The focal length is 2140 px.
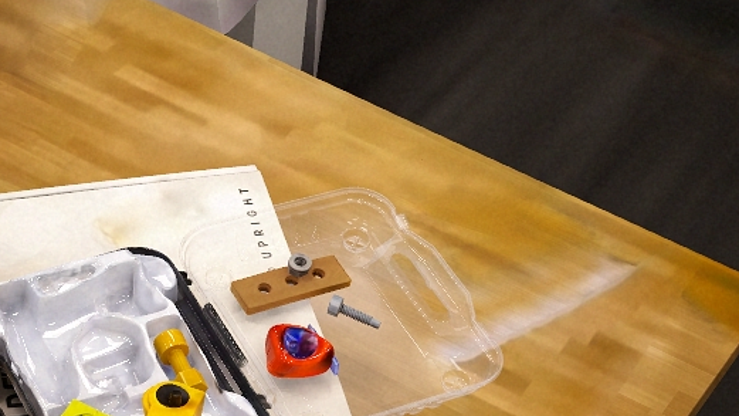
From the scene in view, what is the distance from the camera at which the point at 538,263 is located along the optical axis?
7.733ft

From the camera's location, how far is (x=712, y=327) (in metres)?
2.309

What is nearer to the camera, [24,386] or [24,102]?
[24,386]

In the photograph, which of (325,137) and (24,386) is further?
(325,137)

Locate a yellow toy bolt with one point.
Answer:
(172,345)

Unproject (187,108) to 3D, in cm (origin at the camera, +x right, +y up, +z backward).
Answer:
(-21.2, 11.6, -249.5)

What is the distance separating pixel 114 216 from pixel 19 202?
3.86 inches

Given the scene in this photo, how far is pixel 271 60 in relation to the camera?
2.578 metres

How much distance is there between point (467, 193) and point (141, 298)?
514mm

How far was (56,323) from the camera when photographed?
79.69 inches

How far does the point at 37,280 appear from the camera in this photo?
2024 millimetres

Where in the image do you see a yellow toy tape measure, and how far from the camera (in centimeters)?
(163, 409), 187.8 centimeters

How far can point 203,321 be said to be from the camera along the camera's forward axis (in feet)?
6.660

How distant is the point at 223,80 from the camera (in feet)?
8.335

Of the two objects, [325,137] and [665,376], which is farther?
[325,137]

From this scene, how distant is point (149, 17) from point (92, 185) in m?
0.457

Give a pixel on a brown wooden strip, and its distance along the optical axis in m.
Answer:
(278, 284), 2.102 m

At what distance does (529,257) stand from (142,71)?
0.526m

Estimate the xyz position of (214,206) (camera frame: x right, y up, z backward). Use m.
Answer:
(-0.159, 0.001, -2.205)

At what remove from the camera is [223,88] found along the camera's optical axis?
252.9cm
